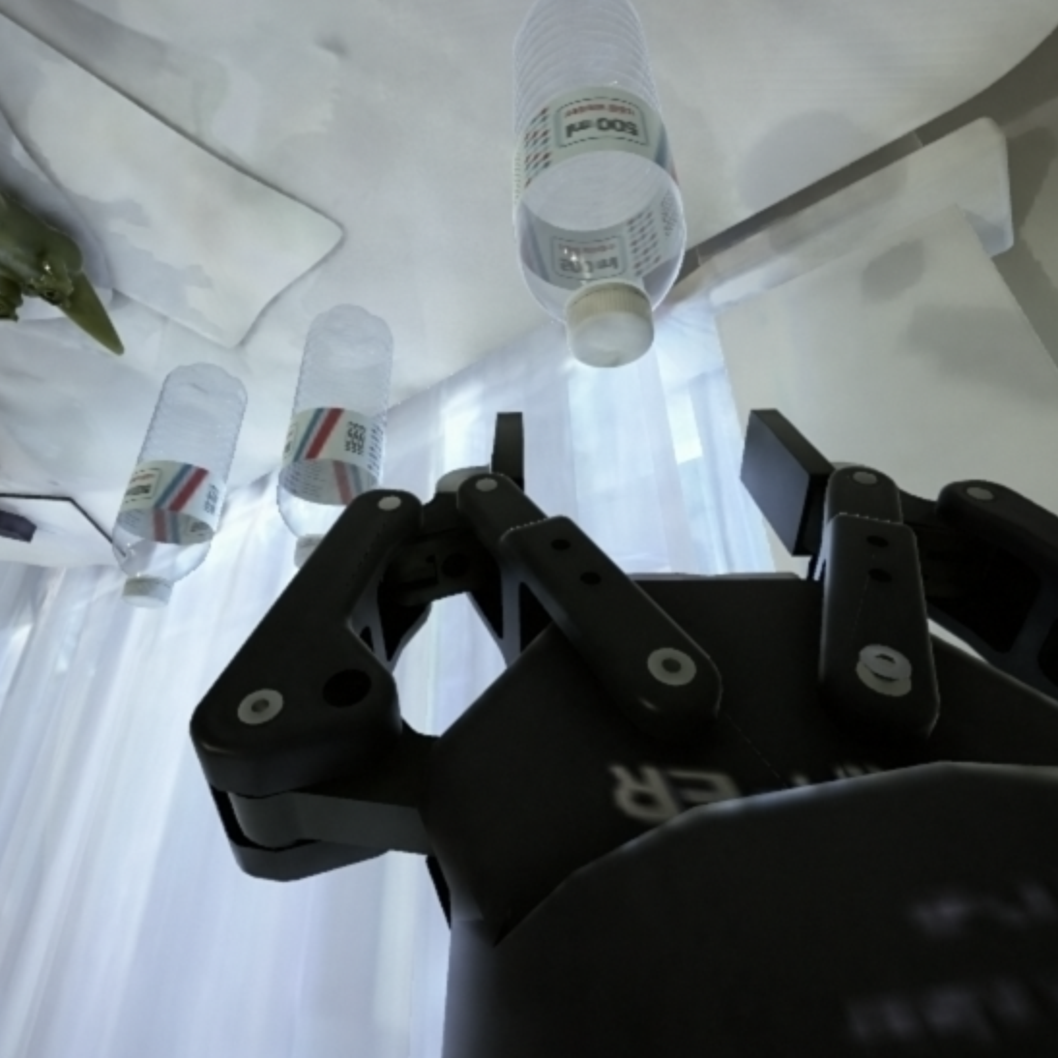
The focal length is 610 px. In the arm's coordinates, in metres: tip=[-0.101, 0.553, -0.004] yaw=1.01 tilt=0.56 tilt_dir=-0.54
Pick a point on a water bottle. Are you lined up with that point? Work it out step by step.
Water bottle: pixel (587, 130)
Spot straight below the gripper: (612, 316)
Offset right in the picture ≈ -0.004 m
Offset up in the picture ≈ 0.019 m
Picture right, in the arm's axes = (cos(yaw), sin(yaw)) = (cos(1.01), sin(1.01)) = (0.532, 0.847)
Picture up, in the arm's axes = (-sin(yaw), cos(yaw)) = (-0.847, 0.532)
Move = offset right * picture right + offset up * picture up = -0.004 * (0.532, 0.847) + 0.019 * (-0.847, 0.532) = (-0.018, 0.007) m
Target = tip + move = (-0.101, 0.553) + (-0.018, 0.007) = (-0.119, 0.560) m
Length of the move = sqrt((-0.018)^2 + 0.007^2) = 0.019 m
Lined up (within 0.02 m)? 0.019 < 0.02, so yes
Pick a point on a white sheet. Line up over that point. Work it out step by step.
White sheet: pixel (109, 163)
Spot straight below the gripper: (612, 316)
Offset right in the picture ≈ -0.260 m
Offset up in the picture ≈ -0.066 m (as if seen from straight overhead; perspective puts the point's pixel above the landing spot)
Picture right, in the arm's axes = (cos(yaw), sin(yaw)) = (cos(1.01), sin(1.01)) = (0.532, 0.847)
Picture up, in the arm's axes = (-sin(yaw), cos(yaw)) = (-0.847, 0.532)
Move = offset right * picture right + offset up * picture up = -0.260 * (0.532, 0.847) + (-0.066) * (-0.847, 0.532) = (-0.082, -0.255) m
Target = tip + move = (-0.101, 0.553) + (-0.082, -0.255) = (-0.183, 0.298) m
Length of the move = sqrt((-0.082)^2 + (-0.255)^2) = 0.268 m
Already lined up (within 0.02 m)? 0.268 >= 0.02, so no
